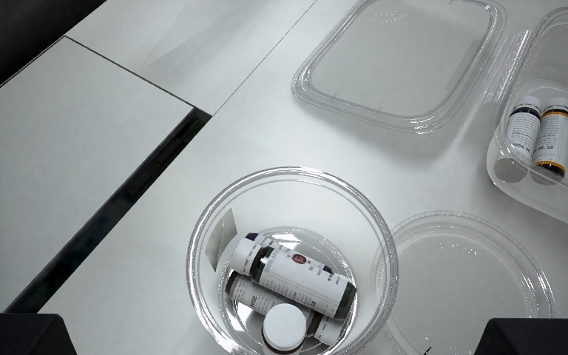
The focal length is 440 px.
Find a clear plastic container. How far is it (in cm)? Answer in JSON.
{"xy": [360, 80], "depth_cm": 37.8}
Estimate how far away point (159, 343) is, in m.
0.289
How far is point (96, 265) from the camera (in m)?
0.312
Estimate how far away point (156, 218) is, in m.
0.331
